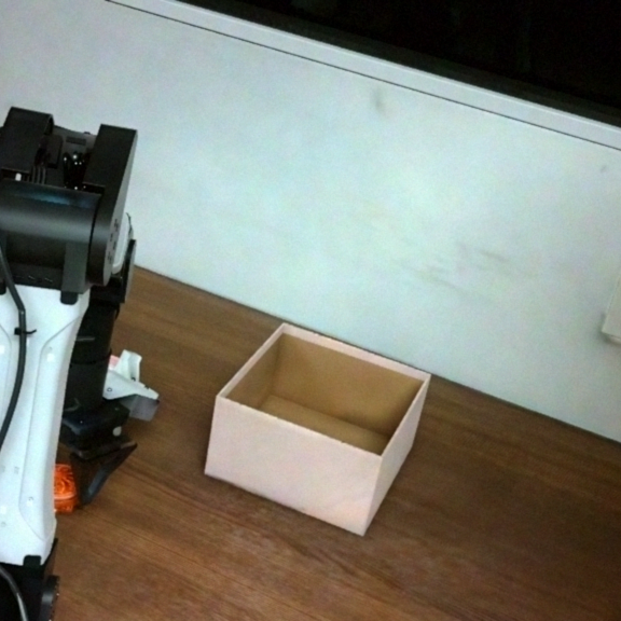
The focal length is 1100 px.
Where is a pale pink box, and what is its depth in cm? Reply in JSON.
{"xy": [354, 414], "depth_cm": 130.1}
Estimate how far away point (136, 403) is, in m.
1.102
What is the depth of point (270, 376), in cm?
130.2
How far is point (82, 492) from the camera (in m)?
1.062
